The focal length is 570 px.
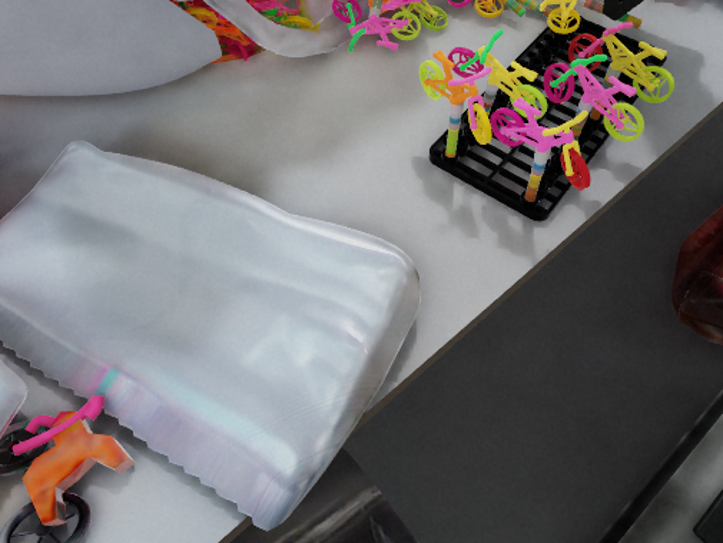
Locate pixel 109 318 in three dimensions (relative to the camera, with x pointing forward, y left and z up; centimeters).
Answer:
(35.1, 15.1, -2.8)

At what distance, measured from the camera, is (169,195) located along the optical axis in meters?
0.397

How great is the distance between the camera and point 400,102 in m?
0.479

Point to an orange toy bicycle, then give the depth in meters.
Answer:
(70,434), 0.329 meters

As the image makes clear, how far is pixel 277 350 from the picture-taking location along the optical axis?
0.333 m

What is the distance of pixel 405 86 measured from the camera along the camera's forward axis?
489 millimetres

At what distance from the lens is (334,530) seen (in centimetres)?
42.2

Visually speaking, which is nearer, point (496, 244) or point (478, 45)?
point (496, 244)

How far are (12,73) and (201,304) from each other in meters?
0.266

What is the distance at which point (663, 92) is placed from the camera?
0.476 m

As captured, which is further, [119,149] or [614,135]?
[119,149]

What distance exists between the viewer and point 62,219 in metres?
0.392

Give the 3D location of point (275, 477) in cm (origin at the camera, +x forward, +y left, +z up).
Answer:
(29.8, 4.4, -10.5)

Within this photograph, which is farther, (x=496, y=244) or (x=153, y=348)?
(x=496, y=244)

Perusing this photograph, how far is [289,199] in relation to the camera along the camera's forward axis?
16.91 inches

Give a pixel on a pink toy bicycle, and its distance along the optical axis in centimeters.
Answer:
(400,25), 50.5 centimeters

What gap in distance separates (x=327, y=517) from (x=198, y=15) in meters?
0.402

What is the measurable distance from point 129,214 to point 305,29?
21.9cm

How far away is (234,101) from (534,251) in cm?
27.8
